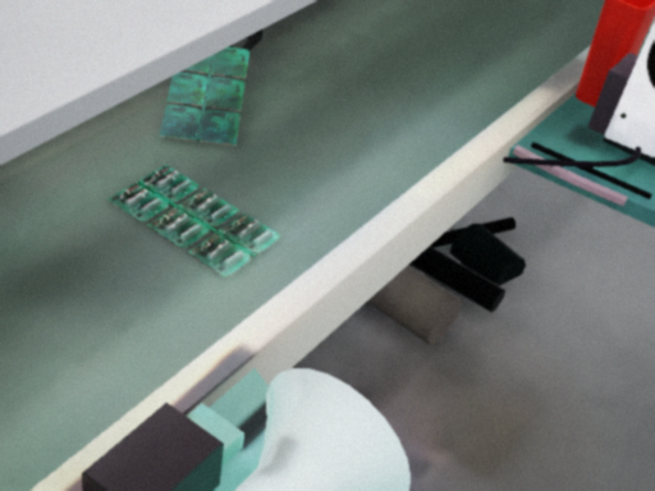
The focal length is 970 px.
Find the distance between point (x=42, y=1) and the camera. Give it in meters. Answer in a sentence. The scene depth at point (x=42, y=1) is 0.7 metres.
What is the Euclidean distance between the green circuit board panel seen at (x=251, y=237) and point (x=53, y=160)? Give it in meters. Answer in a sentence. Taking depth into account, the green circuit board panel seen at (x=251, y=237) and point (x=53, y=160) are 0.3 metres apart.
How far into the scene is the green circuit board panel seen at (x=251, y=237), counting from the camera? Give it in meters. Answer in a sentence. The camera sees the green circuit board panel seen at (x=251, y=237) at a depth of 1.2 metres.
